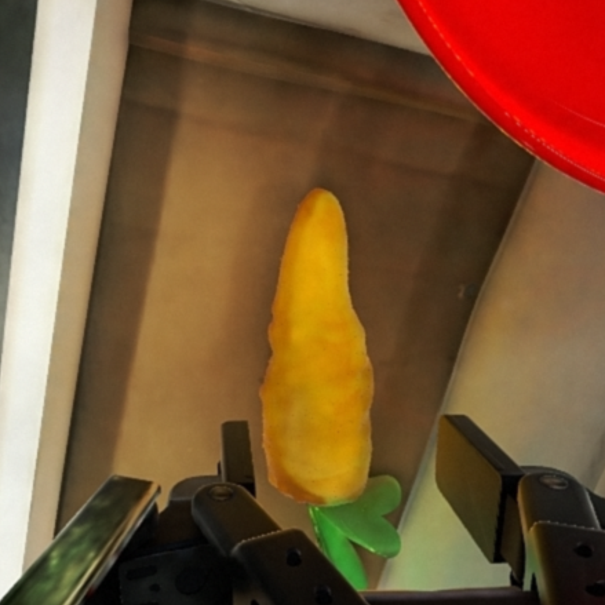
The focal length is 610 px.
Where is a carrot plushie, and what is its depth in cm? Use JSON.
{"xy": [310, 320], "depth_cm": 20.1}
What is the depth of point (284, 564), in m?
0.091
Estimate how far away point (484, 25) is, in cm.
11.2
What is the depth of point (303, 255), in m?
0.198
